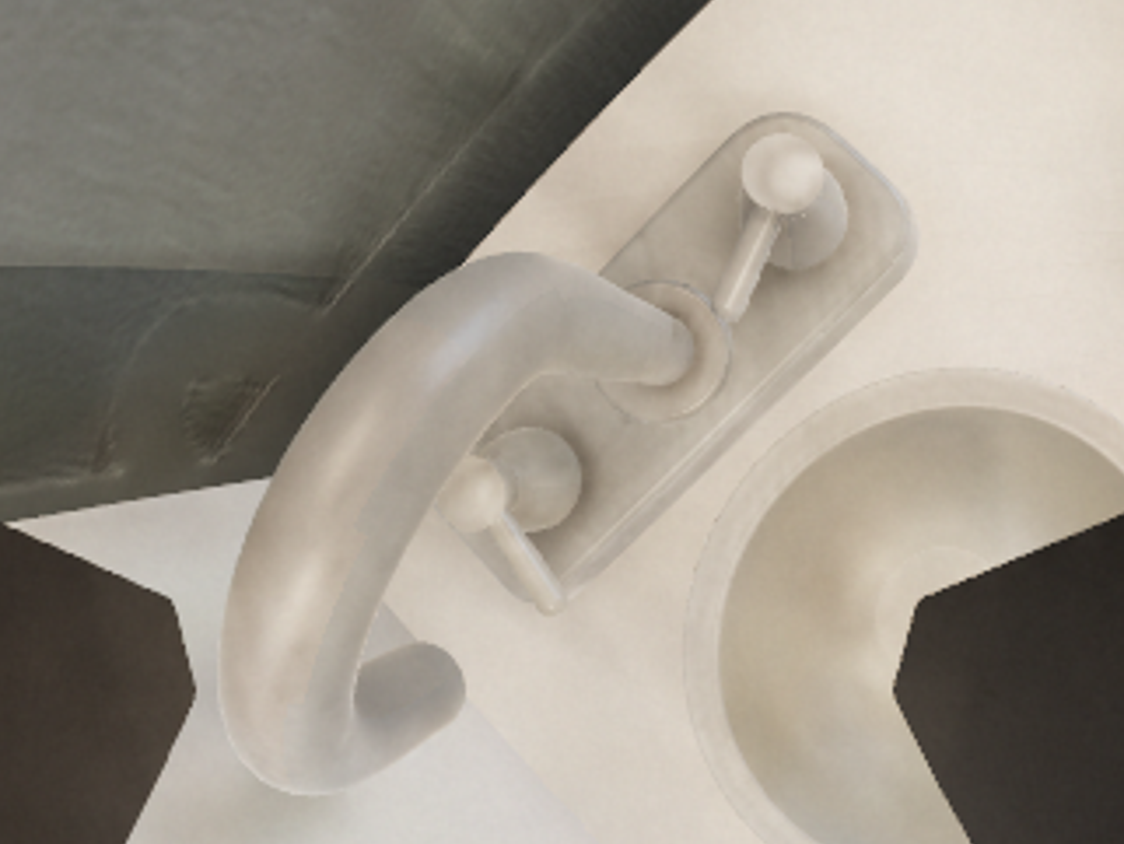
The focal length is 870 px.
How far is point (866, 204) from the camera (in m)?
0.201
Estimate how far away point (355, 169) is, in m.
0.271
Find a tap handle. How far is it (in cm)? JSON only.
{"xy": [505, 488], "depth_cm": 19.7}
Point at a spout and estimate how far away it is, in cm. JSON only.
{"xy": [369, 709], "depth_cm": 13.9}
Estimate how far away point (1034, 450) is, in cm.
22.7
